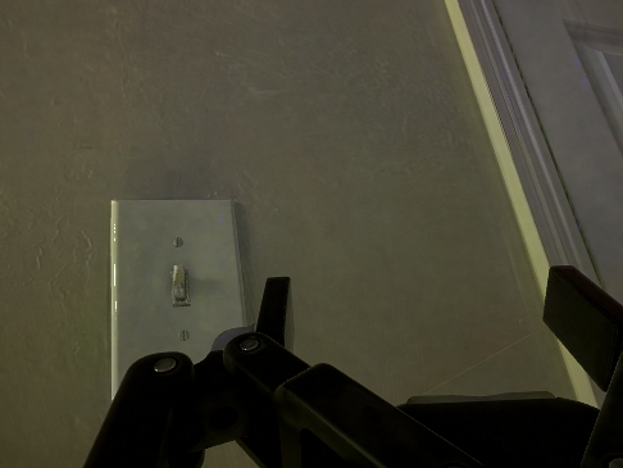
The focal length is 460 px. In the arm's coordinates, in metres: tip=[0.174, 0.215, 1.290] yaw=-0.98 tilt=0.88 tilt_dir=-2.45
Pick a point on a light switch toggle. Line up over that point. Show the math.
Light switch toggle: pixel (177, 276)
Going straight down, the gripper lands: above the picture
Error right in the picture ≈ -0.118 m
Error up in the picture ≈ -0.113 m
Picture right, in the arm's axes = (cos(yaw), sin(yaw)) = (cos(-0.98), sin(-0.98)) = (0.557, -0.830)
Picture up, in the arm's axes = (-sin(yaw), cos(yaw)) = (0.830, 0.557)
Move = error right × picture right + error up × picture up = -0.118 × (0.557, -0.830) + (-0.113) × (0.830, 0.557) = (-0.160, 0.035) m
Goal = tip + move = (0.174, 0.215) + (-0.160, 0.035) = (0.014, 0.250) m
Distance to move = √((-0.160)² + 0.035²) = 0.164 m
Already lined up (within 0.02 m)? 0.164 ≥ 0.02, so no
